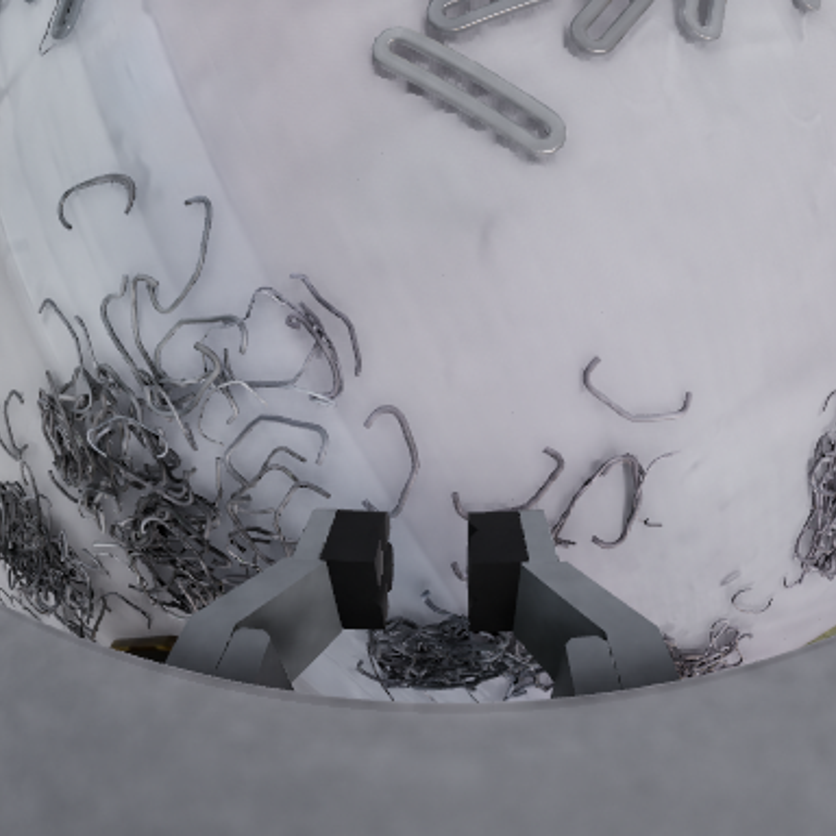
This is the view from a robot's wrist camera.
[request] how should u move the fingers to reach the oval link at (449, 96) (side, height, depth)
I need it in m.
[reply] 0.004 m to the right; 0.096 m up; 0.049 m forward
[request] How do I get my jaws over to point (586, 358)? Need all three directions. I need it in m.
[reply] 0.045 m to the right; 0.022 m up; 0.053 m forward
[request] What translation, sideways and vertical only, points the jaws at point (776, 151)? I need it in m.
[reply] 0.108 m to the right; 0.096 m up
